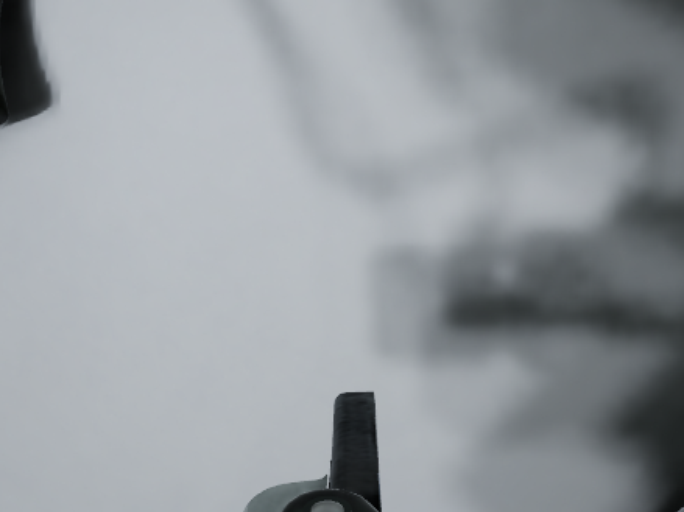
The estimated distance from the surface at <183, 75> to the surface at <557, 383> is 13 centimetres.
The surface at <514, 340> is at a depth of 26 centimetres.
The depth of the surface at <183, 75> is 25 centimetres.
